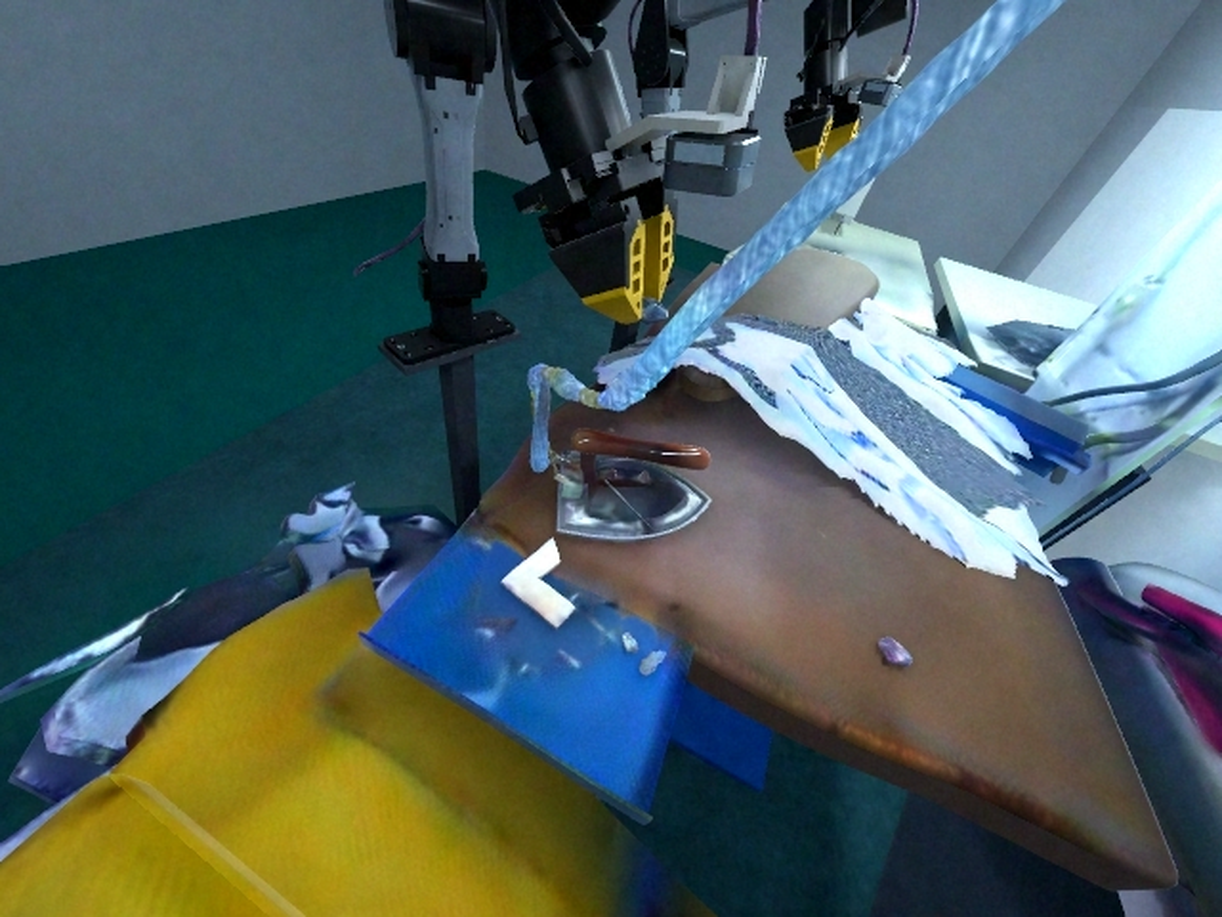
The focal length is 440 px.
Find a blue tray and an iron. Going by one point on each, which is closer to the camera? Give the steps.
Blue tray: pixel (466, 618), depth: about 42.3 cm
Iron: pixel (629, 499), depth: about 51.8 cm
Comparison: 42.3 < 51.8
Answer: blue tray
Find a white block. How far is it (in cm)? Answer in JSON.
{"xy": [556, 612], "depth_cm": 43.6}
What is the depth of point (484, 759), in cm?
37.3
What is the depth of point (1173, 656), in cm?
59.8
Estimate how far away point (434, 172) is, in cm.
49.7
